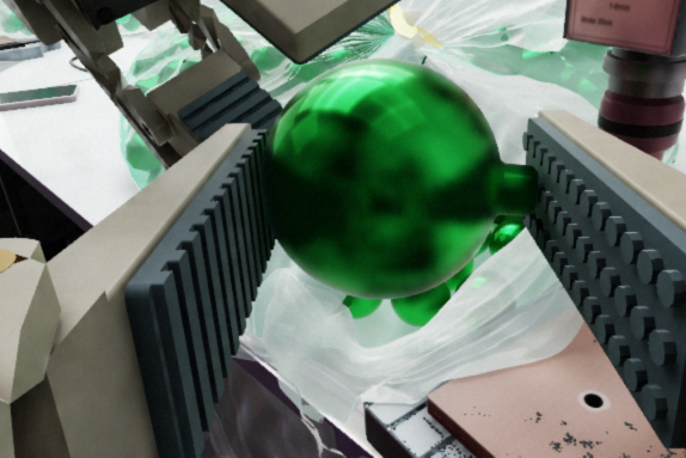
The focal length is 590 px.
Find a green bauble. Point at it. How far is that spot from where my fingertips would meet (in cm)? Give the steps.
Where the fingertips would meet: pixel (396, 175), depth: about 10.2 cm
Green bauble: pixel (340, 196), depth: about 7.7 cm
Ahead = object depth - fingertip depth = 7.7 - 10.2 = -2.5 cm
Right of the fingertips: about -0.8 cm
Down from the fingertips: about 0.4 cm
Total distance = sqrt(ahead^2 + right^2 + down^2) = sqrt((-2.5)^2 + (-0.8)^2 + 0.4^2) = 2.7 cm
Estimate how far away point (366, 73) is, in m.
0.083
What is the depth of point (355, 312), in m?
0.370
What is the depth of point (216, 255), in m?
0.065
